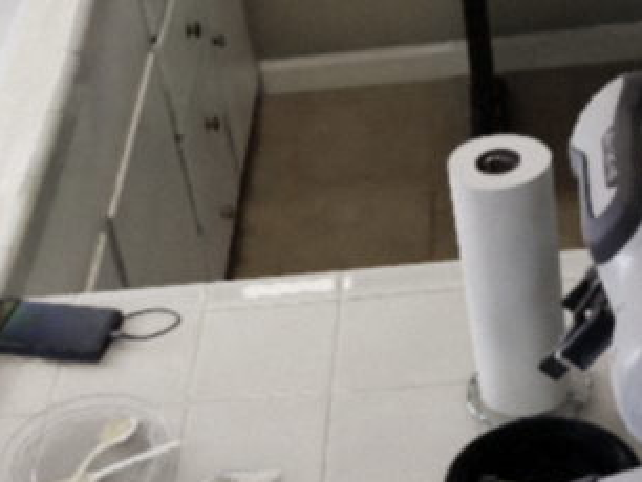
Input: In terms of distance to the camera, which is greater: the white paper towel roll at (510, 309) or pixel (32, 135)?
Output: Pixel (32, 135) is farther.
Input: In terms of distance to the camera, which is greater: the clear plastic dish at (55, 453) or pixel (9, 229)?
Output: Pixel (9, 229) is farther.
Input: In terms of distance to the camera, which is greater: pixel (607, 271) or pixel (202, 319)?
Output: Pixel (202, 319) is farther.
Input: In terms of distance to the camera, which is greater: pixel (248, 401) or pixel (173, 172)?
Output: Pixel (173, 172) is farther.
